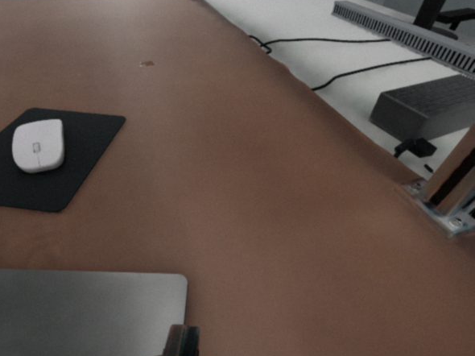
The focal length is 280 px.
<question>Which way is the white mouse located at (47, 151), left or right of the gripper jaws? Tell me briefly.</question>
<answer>Looks like left.</answer>
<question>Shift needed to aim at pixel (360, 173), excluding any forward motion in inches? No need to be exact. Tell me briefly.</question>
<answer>Just 8 inches to the right and 5 inches up.</answer>
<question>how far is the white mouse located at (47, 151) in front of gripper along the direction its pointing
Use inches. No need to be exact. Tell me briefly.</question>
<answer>Approx. 8 inches.</answer>
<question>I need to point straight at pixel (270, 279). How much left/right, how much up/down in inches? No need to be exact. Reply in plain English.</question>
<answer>Needs 3 inches to the right and 0 inches up to point at pixel (270, 279).</answer>
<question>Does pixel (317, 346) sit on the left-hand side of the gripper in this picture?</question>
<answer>Nope.</answer>
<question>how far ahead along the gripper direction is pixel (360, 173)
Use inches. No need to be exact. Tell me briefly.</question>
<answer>Pixel (360, 173): 8 inches.</answer>
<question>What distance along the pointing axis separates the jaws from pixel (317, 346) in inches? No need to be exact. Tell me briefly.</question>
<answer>About 3 inches.</answer>
